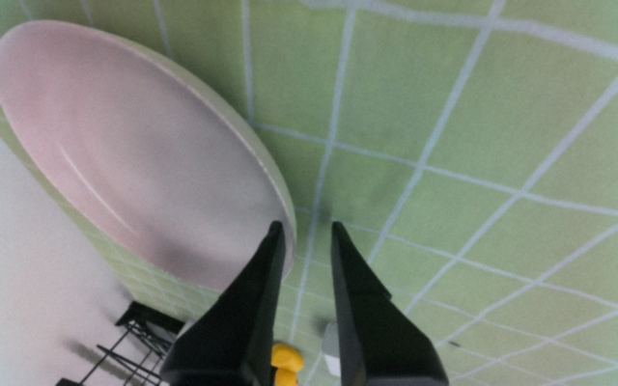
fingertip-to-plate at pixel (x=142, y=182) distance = 5.0 inches.
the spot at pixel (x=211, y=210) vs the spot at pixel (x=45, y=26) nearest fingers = The spot at pixel (x=211, y=210).
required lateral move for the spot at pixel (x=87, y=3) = Left.
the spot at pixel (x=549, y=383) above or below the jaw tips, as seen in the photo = Below.
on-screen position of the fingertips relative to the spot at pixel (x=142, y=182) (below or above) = Below.
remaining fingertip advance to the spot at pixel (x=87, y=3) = 1.7 inches.
